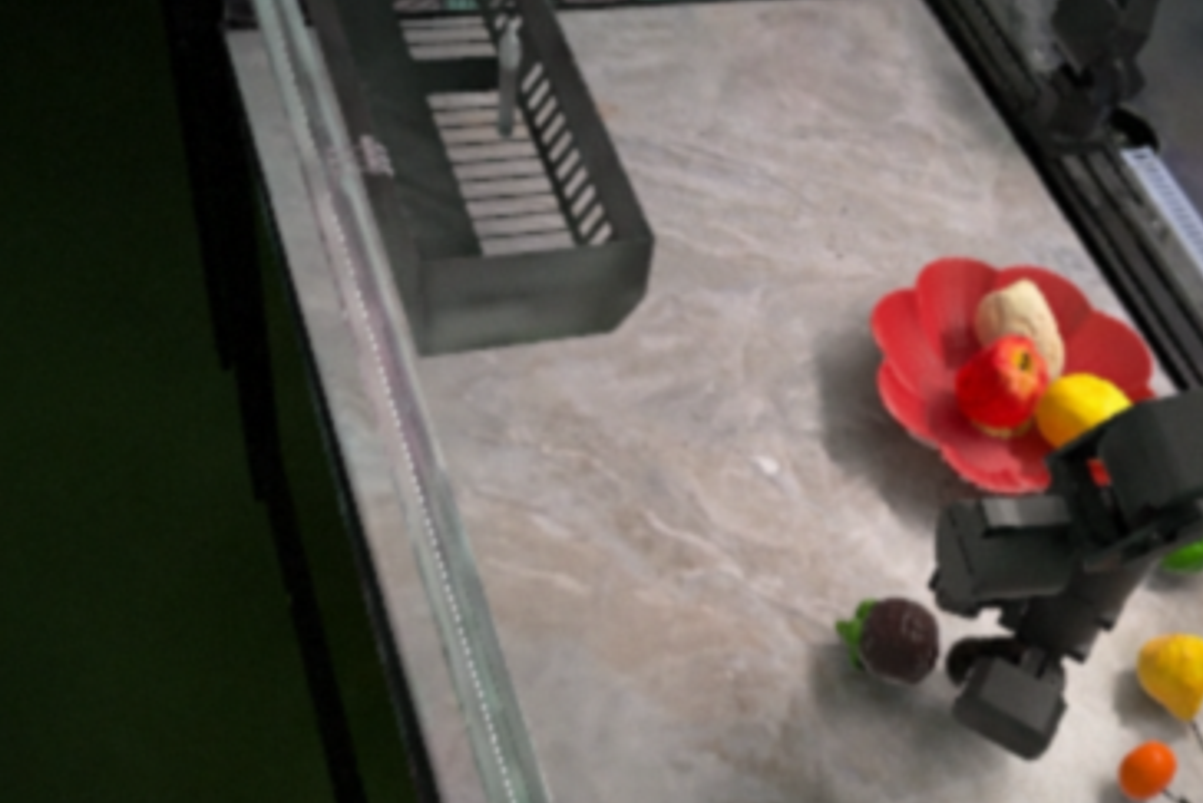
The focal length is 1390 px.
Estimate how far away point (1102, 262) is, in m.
1.305
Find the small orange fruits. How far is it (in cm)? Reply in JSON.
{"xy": [1148, 781], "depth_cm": 95.2}
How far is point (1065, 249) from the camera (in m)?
1.296
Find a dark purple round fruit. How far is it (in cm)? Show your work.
Location: (900, 652)
Endpoints: (846, 642), (937, 642)
Size in pixels = 937 - 846 = 91 px
Real size ≈ 6.4 cm
Depth = focal length * real size / size in pixels = 1390 * 6.4 / 91 = 97.8 cm
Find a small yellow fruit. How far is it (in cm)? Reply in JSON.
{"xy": [1171, 665], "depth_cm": 99.4}
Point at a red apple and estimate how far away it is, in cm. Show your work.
Location: (1006, 398)
Endpoints: (968, 419), (1037, 350)
Size in pixels = sqrt((1037 - 968)^2 + (419 - 350)^2) = 98 px
Real size ≈ 7.6 cm
Depth = focal length * real size / size in pixels = 1390 * 7.6 / 98 = 107.8 cm
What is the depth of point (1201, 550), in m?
1.071
